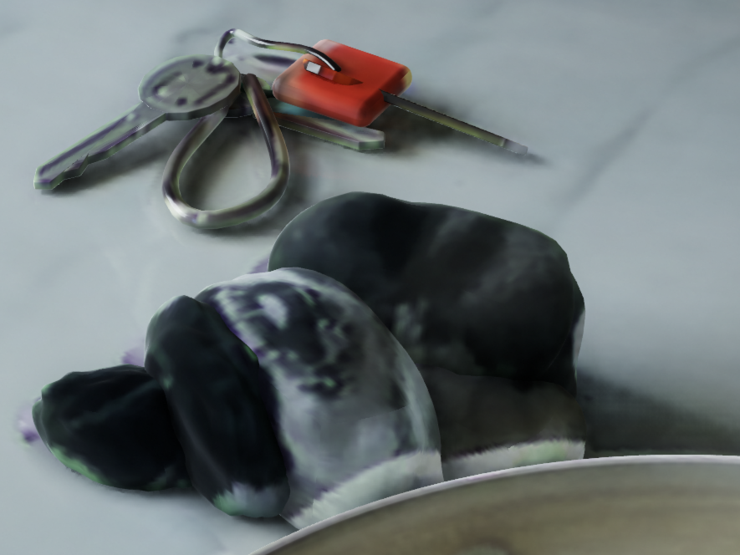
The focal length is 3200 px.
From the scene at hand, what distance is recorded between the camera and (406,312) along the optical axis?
0.557 meters

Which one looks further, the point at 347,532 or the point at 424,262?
the point at 424,262

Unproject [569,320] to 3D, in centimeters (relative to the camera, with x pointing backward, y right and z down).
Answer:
(-54.9, 3.4, 0.7)

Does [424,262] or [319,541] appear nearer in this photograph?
[319,541]

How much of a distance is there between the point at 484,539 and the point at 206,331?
0.066 m

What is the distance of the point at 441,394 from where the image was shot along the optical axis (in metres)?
0.552

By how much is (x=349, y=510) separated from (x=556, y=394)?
0.047 m

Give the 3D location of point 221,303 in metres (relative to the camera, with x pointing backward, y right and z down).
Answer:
(-0.551, -0.026, 0.005)

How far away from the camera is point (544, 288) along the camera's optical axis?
548 mm

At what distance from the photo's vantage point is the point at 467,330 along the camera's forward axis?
21.76 inches

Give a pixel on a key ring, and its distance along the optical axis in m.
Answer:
(361,82), 0.659 m

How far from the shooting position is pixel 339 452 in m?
0.524

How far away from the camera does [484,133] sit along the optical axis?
64.8cm

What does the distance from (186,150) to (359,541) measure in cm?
16.4

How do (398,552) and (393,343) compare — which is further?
(393,343)

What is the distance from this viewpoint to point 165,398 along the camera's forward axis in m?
0.547

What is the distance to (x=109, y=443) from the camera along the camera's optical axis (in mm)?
548

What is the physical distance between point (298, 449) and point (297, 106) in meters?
0.145
